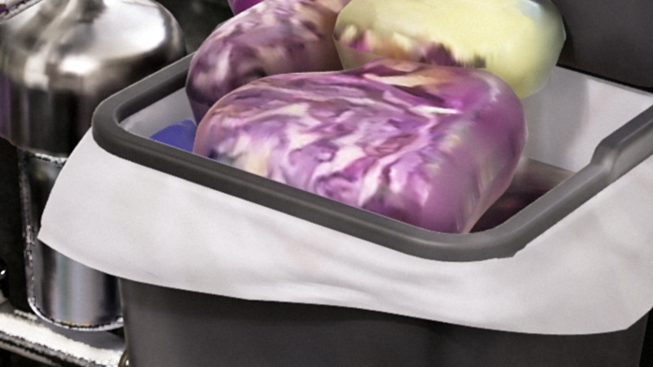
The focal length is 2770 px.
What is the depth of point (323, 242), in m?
0.954
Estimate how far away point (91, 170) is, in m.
1.009
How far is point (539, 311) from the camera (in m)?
0.957
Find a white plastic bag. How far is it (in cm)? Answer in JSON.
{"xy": [129, 231], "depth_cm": 99.8}
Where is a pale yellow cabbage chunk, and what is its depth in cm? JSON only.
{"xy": [515, 48], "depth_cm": 103.8}
